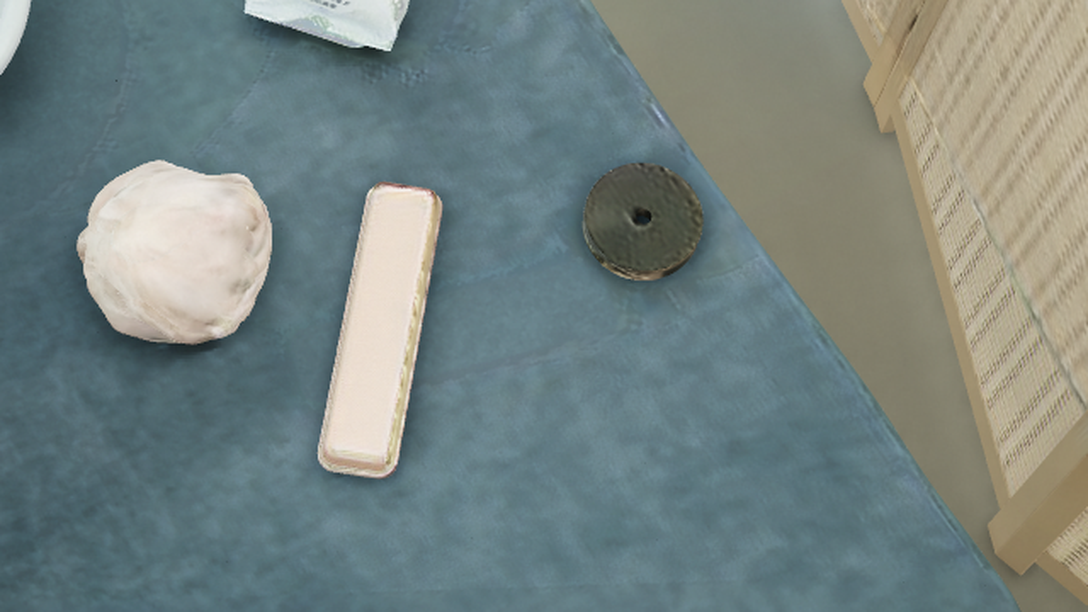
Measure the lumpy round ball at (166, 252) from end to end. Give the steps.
Actual size ≈ 12.4 cm
Edge pixels: (78, 237), (266, 270)
Size in pixels = √((266 − 78)² + (270 − 237)²) = 191 px
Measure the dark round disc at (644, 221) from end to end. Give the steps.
Actual size ≈ 8.2 cm
Edge pixels: (583, 221), (703, 221)
Size in pixels = 703 − 583 = 120 px
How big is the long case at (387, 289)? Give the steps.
Actual size ≈ 19.9 cm
Edge pixels: (355, 470), (406, 185)
Size in pixels = √((406 − 355)² + (470 − 185)²) = 290 px
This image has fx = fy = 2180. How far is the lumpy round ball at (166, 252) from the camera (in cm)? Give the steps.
Distance = focal length × actual size ÷ size in pixels = 2180 × 12.4 ÷ 191 = 141.5 cm
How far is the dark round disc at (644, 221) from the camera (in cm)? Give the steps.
Distance = focal length × actual size ÷ size in pixels = 2180 × 8.2 ÷ 120 = 149.0 cm
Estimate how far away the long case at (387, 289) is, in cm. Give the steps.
Distance = focal length × actual size ÷ size in pixels = 2180 × 19.9 ÷ 290 = 149.6 cm
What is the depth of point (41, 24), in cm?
152.0
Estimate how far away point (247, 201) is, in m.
1.406
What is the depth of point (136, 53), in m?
1.518
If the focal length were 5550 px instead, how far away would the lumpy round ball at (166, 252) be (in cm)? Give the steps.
Distance = focal length × actual size ÷ size in pixels = 5550 × 12.4 ÷ 191 = 360.3 cm
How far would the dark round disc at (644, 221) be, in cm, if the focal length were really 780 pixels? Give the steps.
Distance = focal length × actual size ÷ size in pixels = 780 × 8.2 ÷ 120 = 53.3 cm
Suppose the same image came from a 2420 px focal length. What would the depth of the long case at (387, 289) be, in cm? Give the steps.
Distance = focal length × actual size ÷ size in pixels = 2420 × 19.9 ÷ 290 = 166.1 cm
